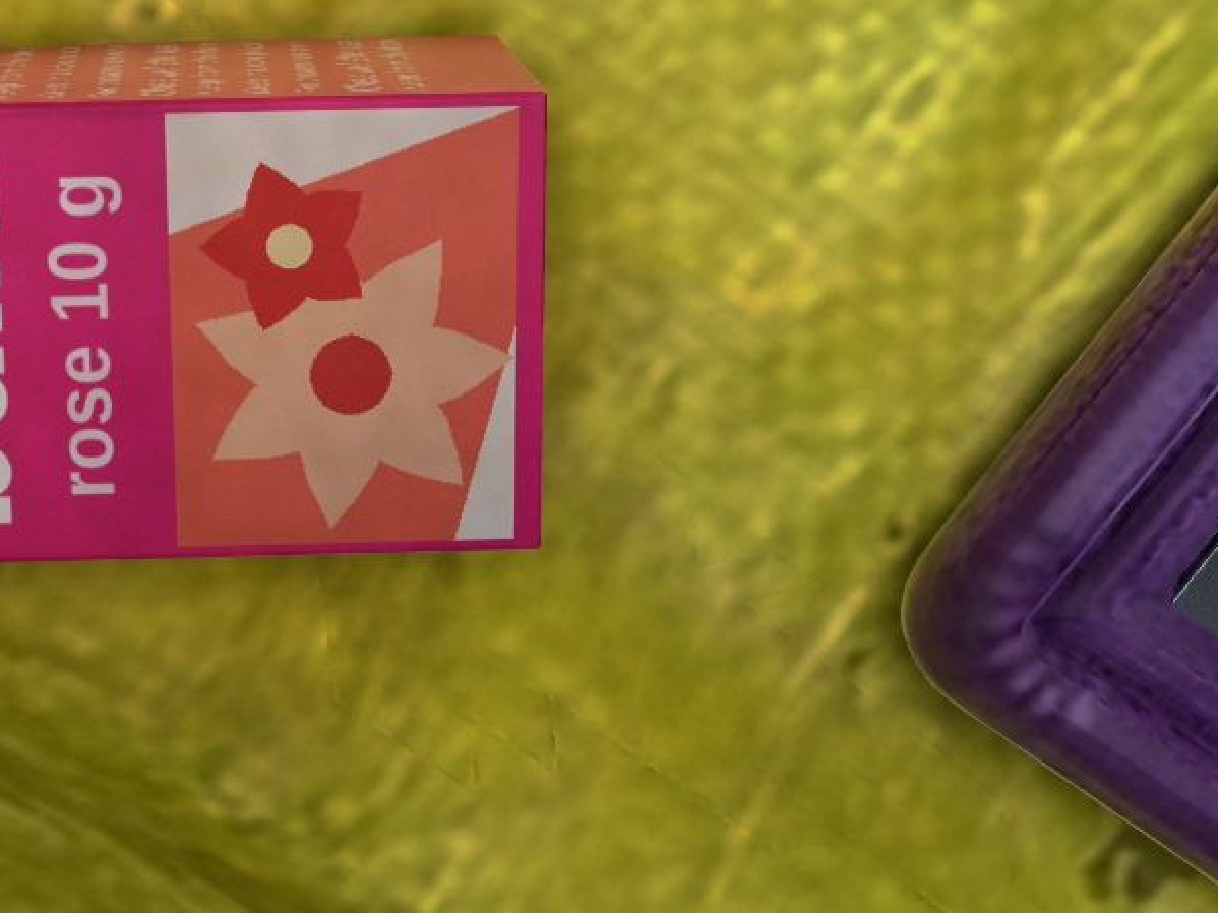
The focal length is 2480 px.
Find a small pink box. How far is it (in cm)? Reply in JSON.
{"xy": [82, 354], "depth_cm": 17.0}
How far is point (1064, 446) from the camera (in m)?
0.195
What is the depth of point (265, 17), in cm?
19.3
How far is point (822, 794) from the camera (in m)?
0.211
